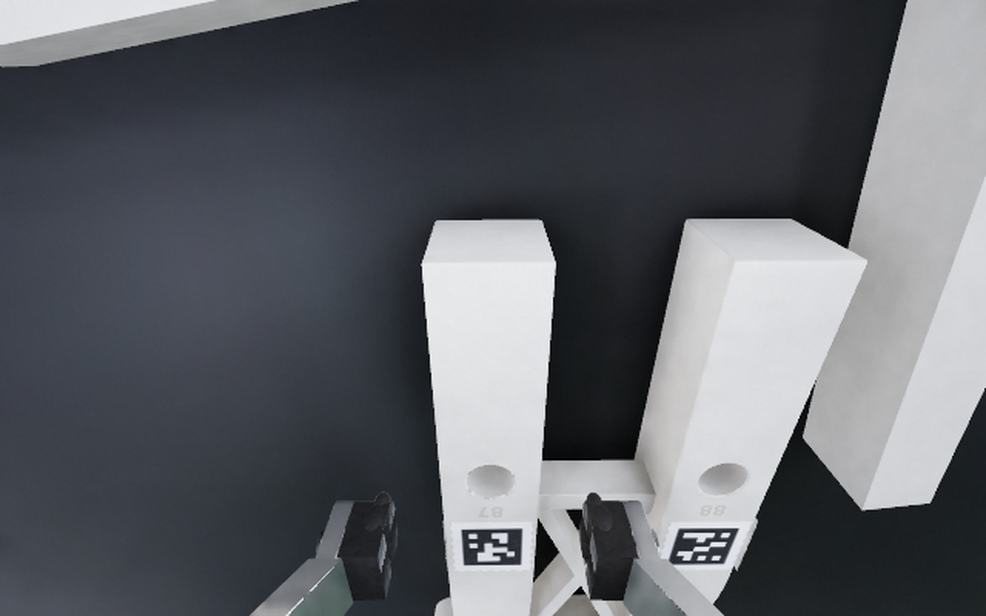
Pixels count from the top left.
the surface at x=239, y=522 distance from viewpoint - 7.5 inches.
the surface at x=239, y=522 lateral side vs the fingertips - Left.
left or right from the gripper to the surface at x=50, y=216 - Left.
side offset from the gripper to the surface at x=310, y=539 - Left by 3.1 inches.
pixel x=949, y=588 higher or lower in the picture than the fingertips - Lower.
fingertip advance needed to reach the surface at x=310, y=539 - 1.7 inches.
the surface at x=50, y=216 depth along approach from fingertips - 1.6 inches.
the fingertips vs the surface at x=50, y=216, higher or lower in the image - Lower.
